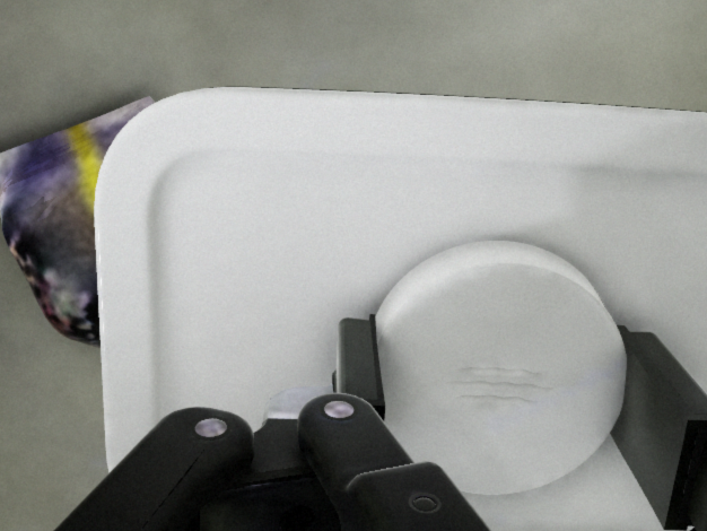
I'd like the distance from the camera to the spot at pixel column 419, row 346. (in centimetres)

15.7 cm

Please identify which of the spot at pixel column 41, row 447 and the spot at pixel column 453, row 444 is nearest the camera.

the spot at pixel column 453, row 444

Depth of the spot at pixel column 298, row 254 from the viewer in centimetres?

16.4 cm

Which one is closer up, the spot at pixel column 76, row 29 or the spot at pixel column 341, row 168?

the spot at pixel column 341, row 168

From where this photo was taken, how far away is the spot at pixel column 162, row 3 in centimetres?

33.3 cm

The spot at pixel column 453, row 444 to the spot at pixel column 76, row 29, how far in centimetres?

25.4 cm

